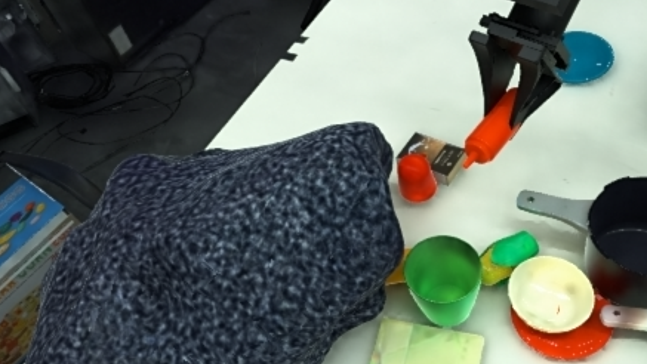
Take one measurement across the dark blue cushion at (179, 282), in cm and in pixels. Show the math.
True span ≈ 37.5 cm
Edges: (28, 350), (389, 190)
Span in pixels = √((389 − 28)² + (350 − 190)²) = 395 px
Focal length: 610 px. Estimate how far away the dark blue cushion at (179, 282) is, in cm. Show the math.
Depth = focal length × true span / span in pixels = 610 × 37.5 / 395 = 57.9 cm
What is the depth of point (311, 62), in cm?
96.2
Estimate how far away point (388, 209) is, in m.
0.57
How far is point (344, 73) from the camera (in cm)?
93.1
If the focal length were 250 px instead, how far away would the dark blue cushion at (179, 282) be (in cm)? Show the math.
Depth = focal length × true span / span in pixels = 250 × 37.5 / 395 = 23.7 cm
